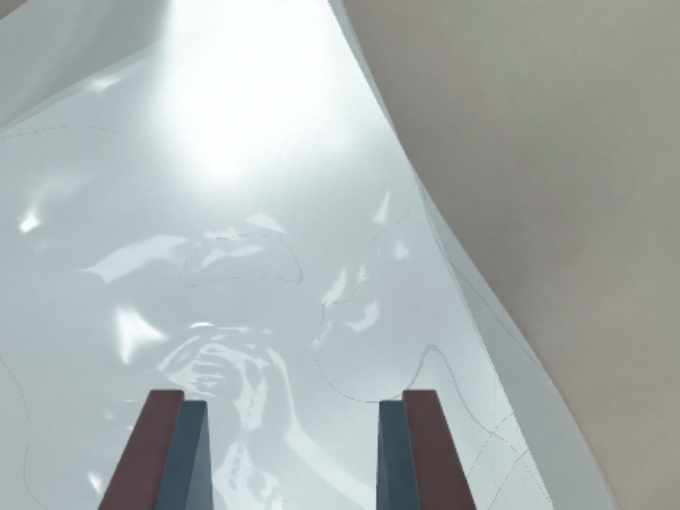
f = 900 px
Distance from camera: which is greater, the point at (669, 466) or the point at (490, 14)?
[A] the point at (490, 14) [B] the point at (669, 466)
[B] the point at (669, 466)

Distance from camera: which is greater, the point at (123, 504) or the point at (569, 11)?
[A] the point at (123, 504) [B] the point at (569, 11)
[B] the point at (569, 11)

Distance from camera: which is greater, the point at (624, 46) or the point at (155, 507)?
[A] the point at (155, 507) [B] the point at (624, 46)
[B] the point at (624, 46)

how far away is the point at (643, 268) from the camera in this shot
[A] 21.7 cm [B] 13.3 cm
[B] 13.3 cm

